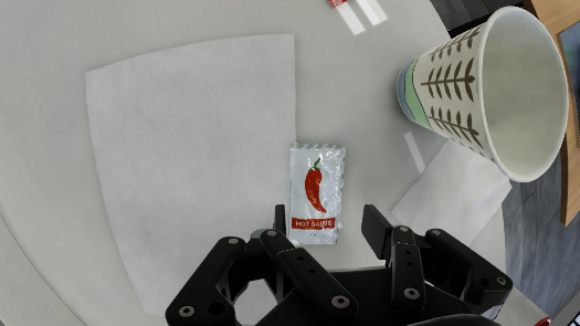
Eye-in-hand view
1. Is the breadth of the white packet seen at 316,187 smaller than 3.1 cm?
Nope.
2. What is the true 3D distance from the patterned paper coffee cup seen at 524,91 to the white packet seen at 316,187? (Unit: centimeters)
17.6 cm.
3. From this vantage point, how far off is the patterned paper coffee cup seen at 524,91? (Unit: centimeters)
10.3 cm.
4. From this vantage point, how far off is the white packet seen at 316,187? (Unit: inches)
7.8 in.
